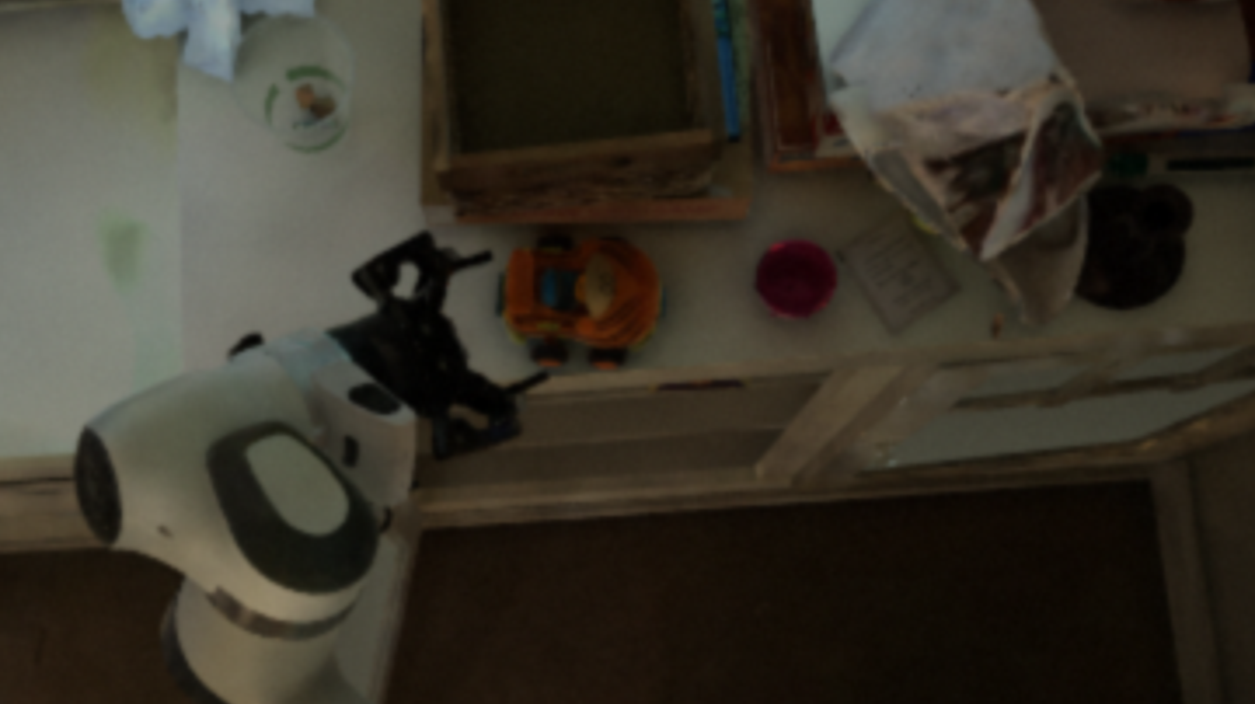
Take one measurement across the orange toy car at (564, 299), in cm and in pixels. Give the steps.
Actual span ~ 12.3 cm
Opposite edges: (499, 296), (665, 306)
Span in pixels = sqrt((665 - 499)**2 + (306 - 296)**2) = 166 px
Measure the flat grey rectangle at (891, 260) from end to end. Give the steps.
Actual span ~ 7.9 cm
Opposite edges: (869, 226), (927, 313)
Span in pixels = sqrt((927 - 869)**2 + (313 - 226)**2) = 105 px
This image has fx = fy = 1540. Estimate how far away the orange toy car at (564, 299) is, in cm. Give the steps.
Distance = focal length * actual span / span in pixels = 1540 * 12.3 / 166 = 114.1 cm
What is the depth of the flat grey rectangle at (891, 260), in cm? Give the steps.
Distance = focal length * actual span / span in pixels = 1540 * 7.9 / 105 = 115.9 cm
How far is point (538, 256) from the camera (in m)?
1.144
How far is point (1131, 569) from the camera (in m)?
2.142
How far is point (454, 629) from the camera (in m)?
2.229
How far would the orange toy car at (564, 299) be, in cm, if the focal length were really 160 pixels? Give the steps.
Distance = focal length * actual span / span in pixels = 160 * 12.3 / 166 = 11.9 cm
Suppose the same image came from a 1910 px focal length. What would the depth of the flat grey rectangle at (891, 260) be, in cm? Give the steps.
Distance = focal length * actual span / span in pixels = 1910 * 7.9 / 105 = 143.7 cm
